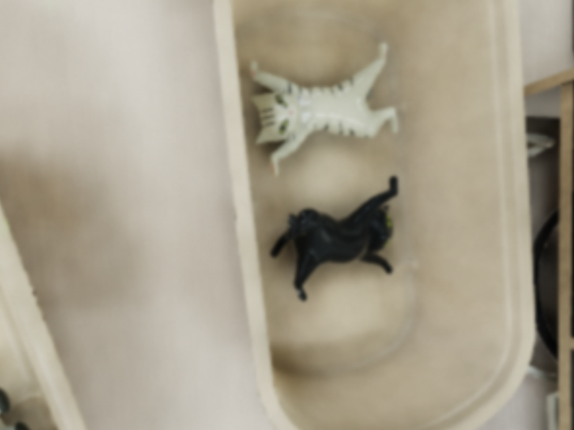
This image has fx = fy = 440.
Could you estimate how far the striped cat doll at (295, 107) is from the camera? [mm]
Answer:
173 millimeters
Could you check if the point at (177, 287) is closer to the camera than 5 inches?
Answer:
no
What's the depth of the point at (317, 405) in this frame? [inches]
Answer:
6.3 inches
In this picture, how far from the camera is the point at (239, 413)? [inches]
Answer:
6.8 inches
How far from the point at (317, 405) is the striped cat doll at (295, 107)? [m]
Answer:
0.112 meters
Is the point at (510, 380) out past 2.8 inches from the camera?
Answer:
yes
